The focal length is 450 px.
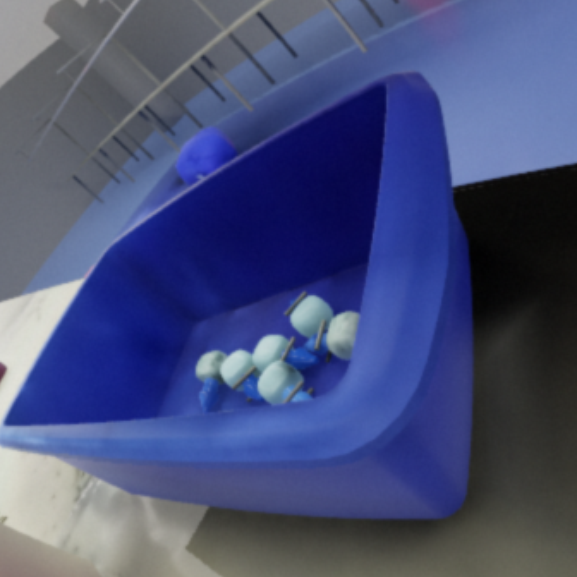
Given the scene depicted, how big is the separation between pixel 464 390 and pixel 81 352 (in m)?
0.14

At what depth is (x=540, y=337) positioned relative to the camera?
94 mm

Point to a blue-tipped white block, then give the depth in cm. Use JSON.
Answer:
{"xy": [270, 352], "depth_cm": 13.7}

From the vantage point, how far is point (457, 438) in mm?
79

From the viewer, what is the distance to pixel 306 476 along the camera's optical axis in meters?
0.07

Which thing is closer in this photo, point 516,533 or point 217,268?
point 516,533

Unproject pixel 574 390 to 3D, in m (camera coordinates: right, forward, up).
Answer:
(0.061, 0.080, -0.021)

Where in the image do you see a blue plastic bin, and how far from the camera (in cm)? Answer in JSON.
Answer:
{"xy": [160, 297], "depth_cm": 19.3}

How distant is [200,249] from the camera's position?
6.60 inches

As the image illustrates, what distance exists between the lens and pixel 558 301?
0.316 ft

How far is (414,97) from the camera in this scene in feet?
0.28

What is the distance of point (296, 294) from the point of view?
16.6cm

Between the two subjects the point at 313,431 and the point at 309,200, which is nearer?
the point at 313,431

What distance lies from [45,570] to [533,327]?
152mm

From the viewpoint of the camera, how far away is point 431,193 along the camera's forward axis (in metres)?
0.06

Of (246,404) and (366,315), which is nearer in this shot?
(366,315)

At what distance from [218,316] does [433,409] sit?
136 millimetres

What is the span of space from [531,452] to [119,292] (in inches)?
6.31

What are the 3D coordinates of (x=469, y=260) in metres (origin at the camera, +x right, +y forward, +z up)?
(0.053, 0.125, 0.008)
